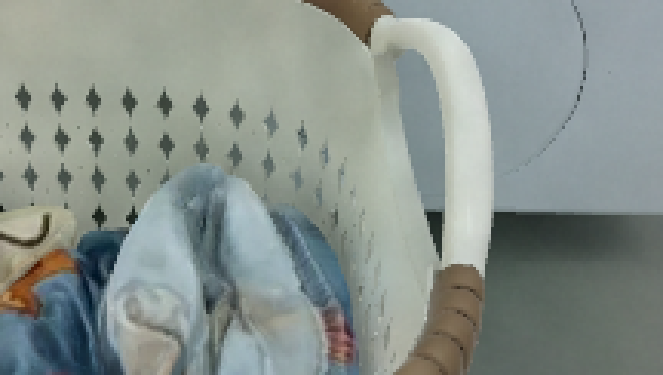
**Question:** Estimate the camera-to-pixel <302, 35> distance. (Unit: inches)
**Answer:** 13.5

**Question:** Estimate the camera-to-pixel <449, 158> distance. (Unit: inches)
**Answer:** 9.2

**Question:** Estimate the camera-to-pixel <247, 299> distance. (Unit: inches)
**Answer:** 12.6

